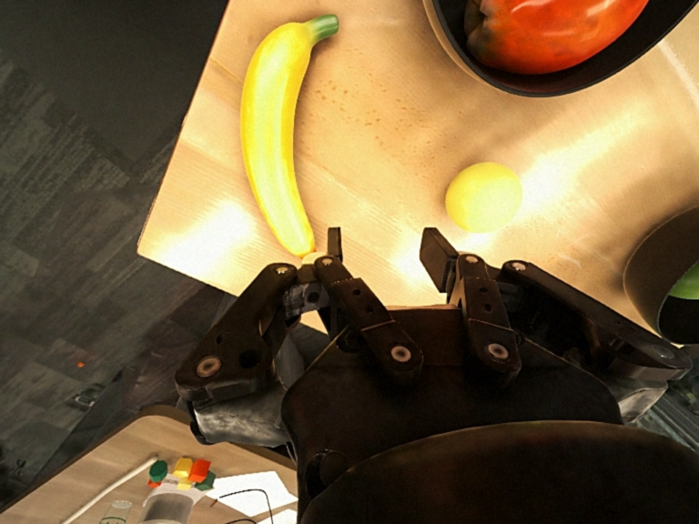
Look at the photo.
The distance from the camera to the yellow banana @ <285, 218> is 21.8 centimetres.
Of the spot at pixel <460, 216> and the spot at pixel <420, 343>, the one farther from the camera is the spot at pixel <460, 216>.
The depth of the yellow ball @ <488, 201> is 20.3 centimetres.
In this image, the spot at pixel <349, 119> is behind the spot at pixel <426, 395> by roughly 15.1 centimetres.
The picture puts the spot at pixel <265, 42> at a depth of 16.5 centimetres.
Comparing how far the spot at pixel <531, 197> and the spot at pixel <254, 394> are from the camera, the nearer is the spot at pixel <254, 394>.
